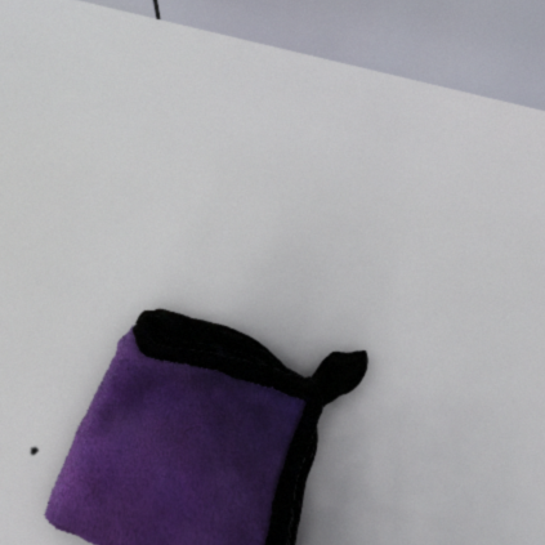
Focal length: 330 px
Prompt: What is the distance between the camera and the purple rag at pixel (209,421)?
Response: about 14.4 centimetres

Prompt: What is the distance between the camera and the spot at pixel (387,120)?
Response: about 27.2 centimetres

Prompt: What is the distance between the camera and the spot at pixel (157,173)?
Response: about 22.7 centimetres

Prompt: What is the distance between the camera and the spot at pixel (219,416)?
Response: about 14.7 centimetres

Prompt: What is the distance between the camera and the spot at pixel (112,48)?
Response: about 27.8 centimetres

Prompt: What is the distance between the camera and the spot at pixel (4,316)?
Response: about 16.9 centimetres

